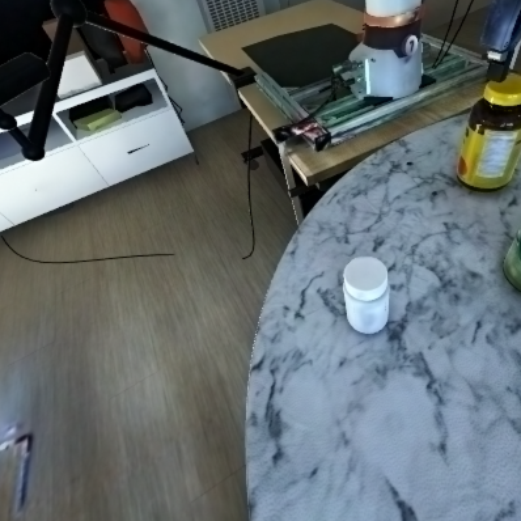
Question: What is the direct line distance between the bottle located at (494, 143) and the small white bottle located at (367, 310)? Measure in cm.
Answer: Approximately 30.5 cm.

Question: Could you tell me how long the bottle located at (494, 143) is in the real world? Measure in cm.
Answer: I'd guess 13.5 cm.

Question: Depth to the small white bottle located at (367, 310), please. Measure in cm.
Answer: It's about 35.8 cm away.

